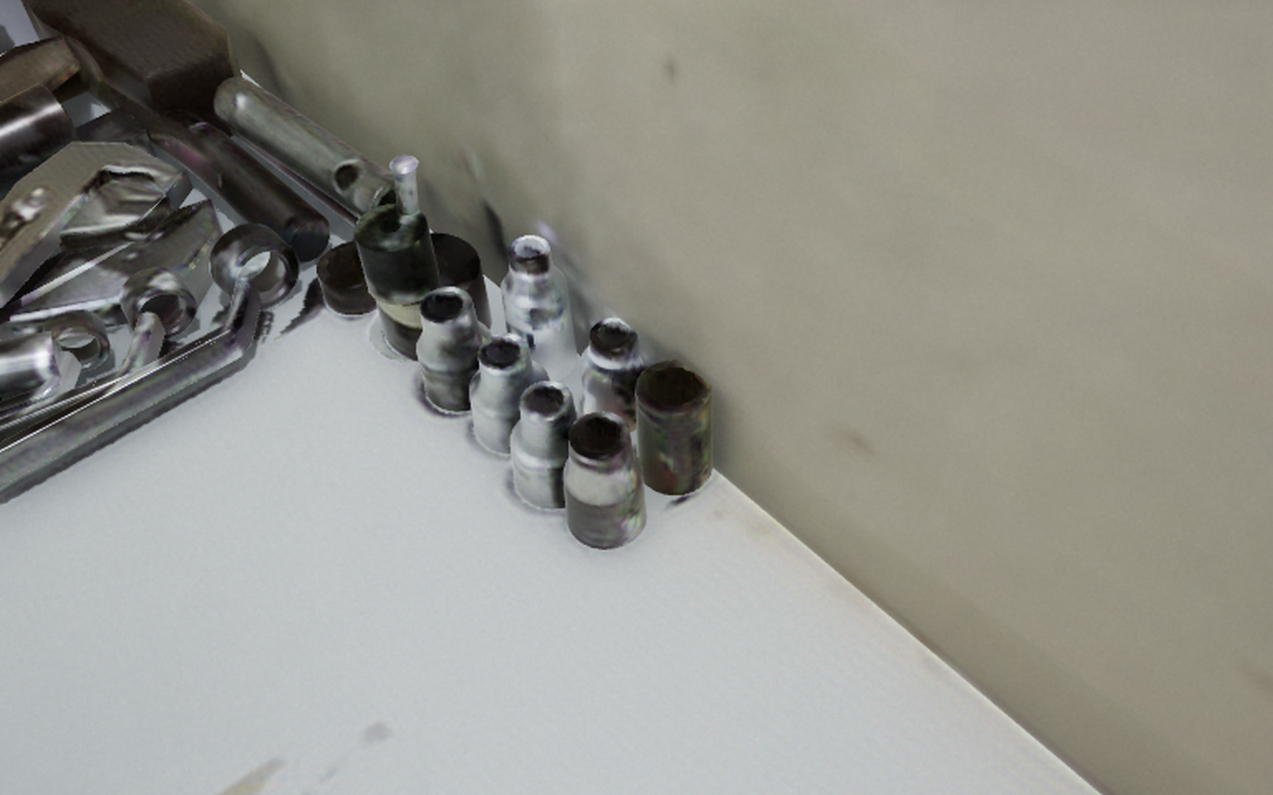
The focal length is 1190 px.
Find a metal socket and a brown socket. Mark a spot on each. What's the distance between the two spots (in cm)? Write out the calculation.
Metal socket: pixel (604, 481), depth ≈ 32.5 cm
Brown socket: pixel (688, 467), depth ≈ 34.7 cm
Gap across the image ≈ 2.4 cm
Depth gap = 34.7 − 32.5 = 2.2 cm
Distance = √(gap across the image² + depth gap²) = √(2.4² + 2.2²) = 3.3 cm
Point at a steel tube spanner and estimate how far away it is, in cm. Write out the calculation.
Position in the image: (272, 126)
Edges: (290, 169), (319, 126)
Span in pixels = √((319 − 290)² + (169 − 126)²) = 52 px
True span ≈ 1.9 cm
Depth = focal length × true span ÷ span in pixels = 1190 × 1.9 ÷ 52 = 43.5 cm
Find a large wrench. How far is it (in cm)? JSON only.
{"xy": [116, 202], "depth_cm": 41.7}
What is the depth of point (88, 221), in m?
0.413
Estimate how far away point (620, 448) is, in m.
0.320
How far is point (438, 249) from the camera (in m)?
0.394
